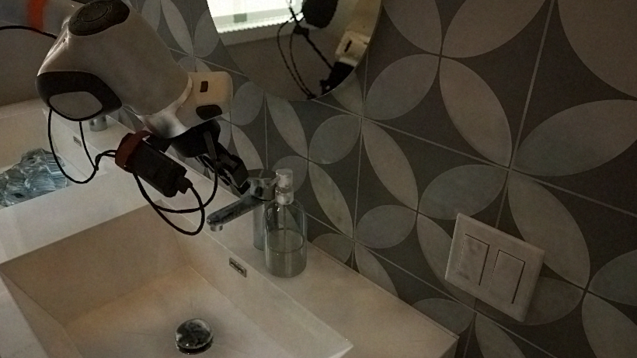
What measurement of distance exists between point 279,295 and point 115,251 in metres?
0.38

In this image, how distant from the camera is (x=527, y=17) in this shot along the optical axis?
49.3 centimetres

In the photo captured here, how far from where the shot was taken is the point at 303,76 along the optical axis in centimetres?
74.0

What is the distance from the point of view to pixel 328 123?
0.76 metres

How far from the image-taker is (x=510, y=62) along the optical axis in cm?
52.1

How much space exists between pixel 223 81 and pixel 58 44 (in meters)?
0.20

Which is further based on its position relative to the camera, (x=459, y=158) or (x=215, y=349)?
(x=215, y=349)

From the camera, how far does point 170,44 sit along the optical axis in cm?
101.9

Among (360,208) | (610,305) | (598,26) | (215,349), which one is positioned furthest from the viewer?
(215,349)

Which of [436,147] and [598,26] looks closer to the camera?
[598,26]

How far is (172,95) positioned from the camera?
594 mm

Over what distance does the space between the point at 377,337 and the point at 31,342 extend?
50.7 centimetres

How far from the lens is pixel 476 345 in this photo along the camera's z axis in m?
0.69

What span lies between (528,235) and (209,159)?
1.458 ft

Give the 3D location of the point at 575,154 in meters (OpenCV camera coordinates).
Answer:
(0.268, -0.026, 0.507)

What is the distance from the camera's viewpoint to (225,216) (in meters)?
0.79

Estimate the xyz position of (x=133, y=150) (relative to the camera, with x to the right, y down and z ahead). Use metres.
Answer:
(-0.253, -0.039, 0.640)
